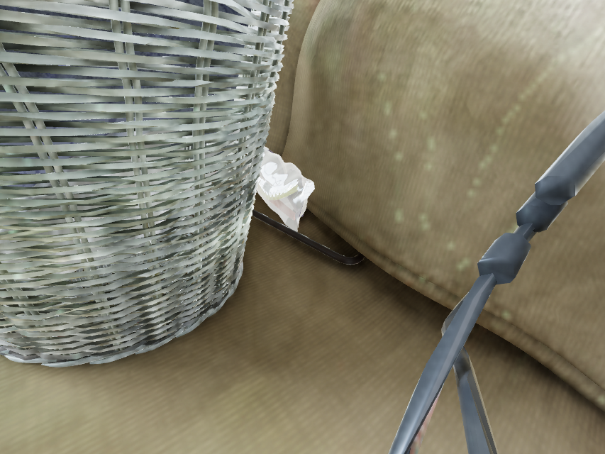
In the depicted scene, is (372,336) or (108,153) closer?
(108,153)

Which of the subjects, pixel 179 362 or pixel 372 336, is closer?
pixel 179 362

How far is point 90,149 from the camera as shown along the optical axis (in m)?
0.113

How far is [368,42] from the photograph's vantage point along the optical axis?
0.234 m

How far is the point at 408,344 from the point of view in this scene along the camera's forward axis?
8.21 inches

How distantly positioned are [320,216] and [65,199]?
220 millimetres

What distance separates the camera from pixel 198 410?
6.38 inches

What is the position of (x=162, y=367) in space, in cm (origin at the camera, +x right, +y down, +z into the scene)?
(-8.3, 8.4, 18.3)

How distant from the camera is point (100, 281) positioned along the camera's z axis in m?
0.148

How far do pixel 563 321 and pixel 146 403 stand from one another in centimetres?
23.5

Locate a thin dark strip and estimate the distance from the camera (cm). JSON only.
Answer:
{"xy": [263, 217], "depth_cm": 31.8}

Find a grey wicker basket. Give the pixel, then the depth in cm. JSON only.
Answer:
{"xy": [84, 342], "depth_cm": 17.3}

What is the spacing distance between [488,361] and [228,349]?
17.2cm

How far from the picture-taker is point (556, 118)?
0.159m

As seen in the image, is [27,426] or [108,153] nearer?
[108,153]

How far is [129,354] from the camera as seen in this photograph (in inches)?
7.38

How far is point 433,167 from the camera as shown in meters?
0.195

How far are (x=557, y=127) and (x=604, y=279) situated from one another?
8.5cm

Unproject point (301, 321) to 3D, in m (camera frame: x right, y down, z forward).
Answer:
(0.000, 0.070, 0.222)
